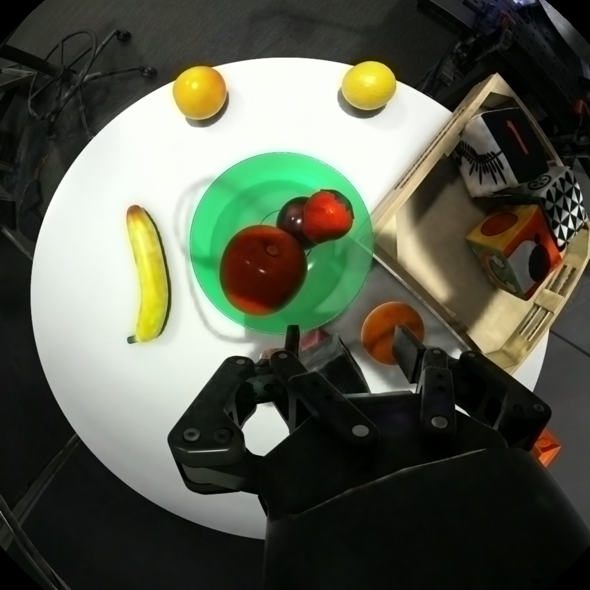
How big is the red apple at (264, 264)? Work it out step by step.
Physical size ~ 7.7 cm
Opposite edges: (241, 311), (282, 230)
Apparent size = sqrt((282 - 241)**2 + (311 - 230)**2) = 91 px
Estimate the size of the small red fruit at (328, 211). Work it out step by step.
Physical size ~ 4.3 cm
Opposite edges: (327, 241), (330, 189)
Apparent size = sqrt((330 - 327)**2 + (241 - 189)**2) = 52 px
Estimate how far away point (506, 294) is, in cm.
29.3
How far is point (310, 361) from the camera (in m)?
0.239
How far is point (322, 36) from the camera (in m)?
0.741
